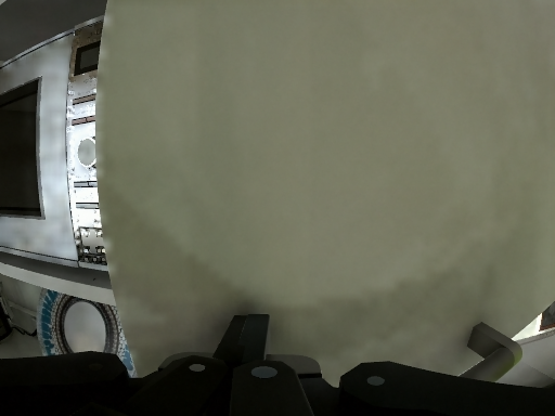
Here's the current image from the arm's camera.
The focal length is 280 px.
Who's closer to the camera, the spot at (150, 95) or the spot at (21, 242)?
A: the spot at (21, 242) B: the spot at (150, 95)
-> B
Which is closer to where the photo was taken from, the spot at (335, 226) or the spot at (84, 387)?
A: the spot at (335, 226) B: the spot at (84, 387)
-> B
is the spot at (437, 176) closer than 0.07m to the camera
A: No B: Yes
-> A
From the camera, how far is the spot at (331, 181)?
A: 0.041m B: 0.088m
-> B
